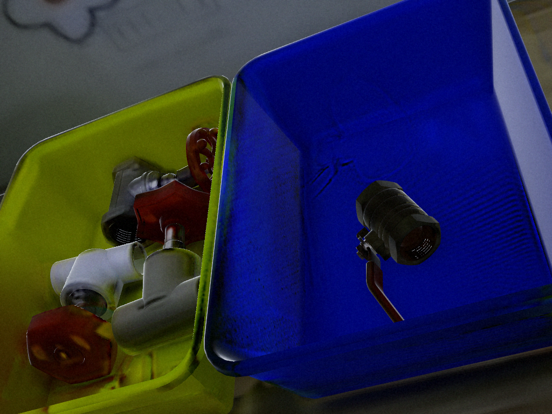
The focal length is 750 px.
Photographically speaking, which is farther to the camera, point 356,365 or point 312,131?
point 312,131

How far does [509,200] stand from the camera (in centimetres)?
44.0

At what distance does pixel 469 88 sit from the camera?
514mm

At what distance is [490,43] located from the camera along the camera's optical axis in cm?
48.9

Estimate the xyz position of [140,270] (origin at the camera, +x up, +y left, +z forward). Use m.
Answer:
(-0.045, 0.096, 0.533)

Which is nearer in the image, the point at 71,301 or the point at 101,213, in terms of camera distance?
the point at 71,301

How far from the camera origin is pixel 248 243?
0.427 m

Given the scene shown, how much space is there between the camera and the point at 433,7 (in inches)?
19.19

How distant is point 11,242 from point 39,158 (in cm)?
8.2

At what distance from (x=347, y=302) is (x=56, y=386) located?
205 mm

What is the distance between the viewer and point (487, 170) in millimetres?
464

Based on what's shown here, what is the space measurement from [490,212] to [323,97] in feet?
0.496

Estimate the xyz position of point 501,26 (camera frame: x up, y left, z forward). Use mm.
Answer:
(106, -133, 443)

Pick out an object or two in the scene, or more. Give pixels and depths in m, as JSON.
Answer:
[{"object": "white stop valve", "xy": [91, 349], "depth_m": 0.463}, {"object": "ball valve", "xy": [375, 207], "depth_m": 0.440}, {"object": "grey plastic stop valve", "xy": [171, 278], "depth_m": 0.463}]

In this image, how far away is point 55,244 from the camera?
559mm

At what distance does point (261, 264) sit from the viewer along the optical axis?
429 mm

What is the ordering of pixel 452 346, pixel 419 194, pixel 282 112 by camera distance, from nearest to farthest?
pixel 452 346 < pixel 419 194 < pixel 282 112

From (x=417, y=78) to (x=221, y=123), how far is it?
0.140m
